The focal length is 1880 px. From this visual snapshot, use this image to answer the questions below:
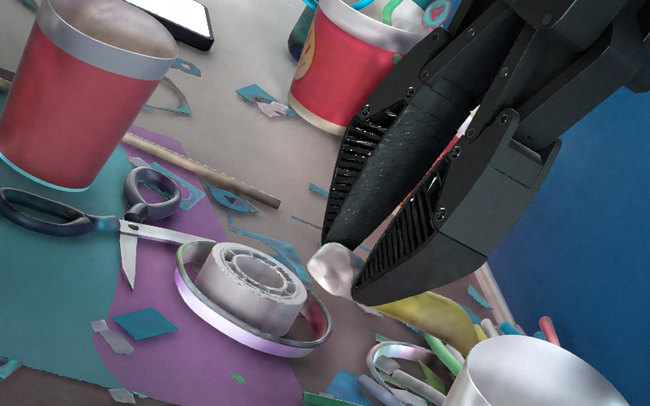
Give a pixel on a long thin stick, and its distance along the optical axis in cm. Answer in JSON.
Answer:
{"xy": [250, 191], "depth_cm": 105.2}

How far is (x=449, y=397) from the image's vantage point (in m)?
0.65

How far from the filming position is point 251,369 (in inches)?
34.08

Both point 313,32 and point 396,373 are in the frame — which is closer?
point 396,373

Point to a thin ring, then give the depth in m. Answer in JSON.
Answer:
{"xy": [190, 290], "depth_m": 0.889}

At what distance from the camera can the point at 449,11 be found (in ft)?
3.93

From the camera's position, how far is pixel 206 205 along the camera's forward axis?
101.4 cm

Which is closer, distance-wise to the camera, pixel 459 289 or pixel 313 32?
pixel 459 289

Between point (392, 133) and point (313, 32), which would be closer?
point (392, 133)

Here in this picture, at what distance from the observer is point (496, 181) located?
675 mm

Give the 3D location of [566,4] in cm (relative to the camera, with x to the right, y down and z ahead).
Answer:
(8.4, -6.9, 65.0)

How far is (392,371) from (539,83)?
0.29 meters

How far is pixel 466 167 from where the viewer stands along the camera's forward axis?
0.68 m

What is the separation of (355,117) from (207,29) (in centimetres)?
53.4

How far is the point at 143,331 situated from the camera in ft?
2.76

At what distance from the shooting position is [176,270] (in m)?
0.91

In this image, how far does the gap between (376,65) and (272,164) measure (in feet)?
0.37

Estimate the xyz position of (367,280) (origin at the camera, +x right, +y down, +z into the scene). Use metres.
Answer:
(0.016, 0.029, 0.705)

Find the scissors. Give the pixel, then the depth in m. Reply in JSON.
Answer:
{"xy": [127, 251], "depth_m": 0.903}

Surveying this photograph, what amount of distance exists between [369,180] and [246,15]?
2.173 ft
